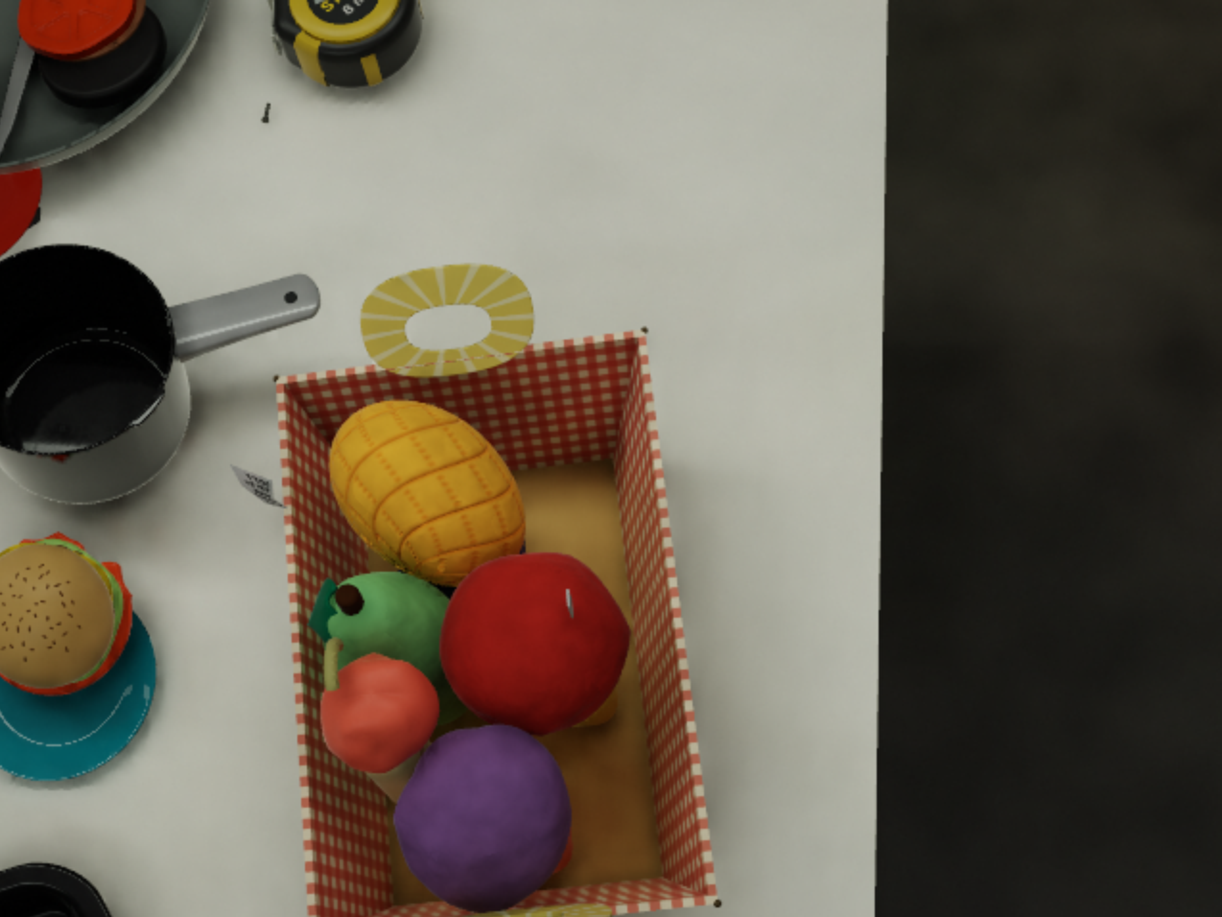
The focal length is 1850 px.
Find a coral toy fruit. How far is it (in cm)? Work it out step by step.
Position in the image: (359, 728)
Edges: (322, 695), (431, 733)
Span in the image = sqrt((431 - 322)^2 + (733 - 695)^2) = 115 px
Actual span ≈ 4.8 cm
Depth = focal length * actual span / span in the image = 1850 * 4.8 / 115 = 77.2 cm
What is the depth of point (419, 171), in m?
0.997
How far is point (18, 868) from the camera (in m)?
0.877
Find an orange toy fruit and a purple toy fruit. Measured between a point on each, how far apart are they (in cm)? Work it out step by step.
Orange toy fruit: pixel (378, 476), depth ≈ 79.8 cm
Purple toy fruit: pixel (507, 825), depth ≈ 75.9 cm
Offset in the image plane ≈ 15.5 cm
Depth offset = 79.8 - 75.9 = 3.9 cm
Total distance = sqrt(offset in the image plane^2 + depth offset^2) = sqrt(15.5^2 + 3.9^2) = 16.0 cm
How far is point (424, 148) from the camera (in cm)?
100.1
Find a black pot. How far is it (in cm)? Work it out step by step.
Position in the image: (54, 357)
Edges: (19, 253), (187, 421)
Span in the image = sqrt((187 - 19)^2 + (421 - 253)^2) = 238 px
Actual span ≈ 11.7 cm
Depth = focal length * actual span / span in the image = 1850 * 11.7 / 238 = 90.9 cm
